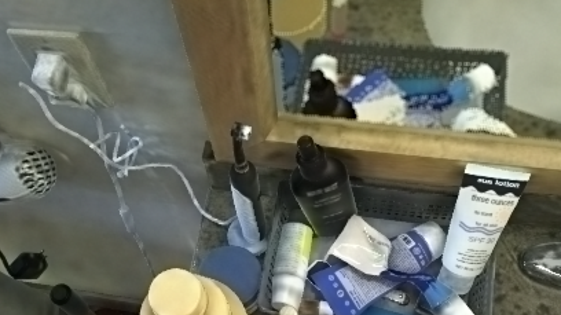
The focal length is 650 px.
What size is the white squeeze tube near (488,194) along its longest edge? Roughly is fine. Reply in plain English.
11cm end to end.

I'd like to know the width of the white squeeze tube near (488,194). Roughly is fine. Reply in plain English.
It measures about 5cm.

